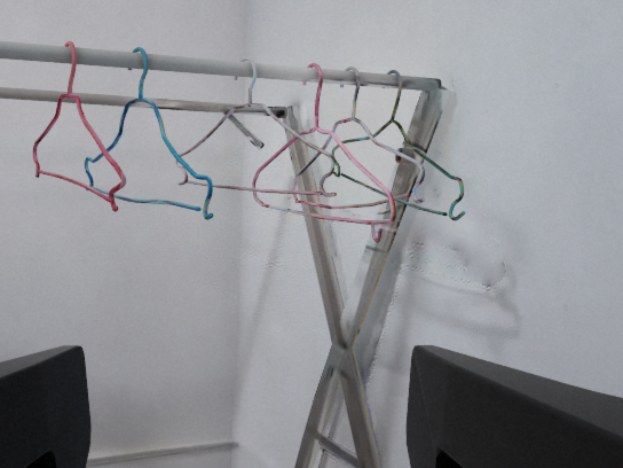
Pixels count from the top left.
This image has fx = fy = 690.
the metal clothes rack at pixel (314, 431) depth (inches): 57.4
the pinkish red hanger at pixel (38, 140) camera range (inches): 38.4
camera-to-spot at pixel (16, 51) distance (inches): 31.7
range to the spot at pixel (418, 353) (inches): 3.4
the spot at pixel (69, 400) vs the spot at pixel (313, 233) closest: spot at pixel (69, 400)
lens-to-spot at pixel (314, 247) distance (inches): 57.1
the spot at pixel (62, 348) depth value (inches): 3.2
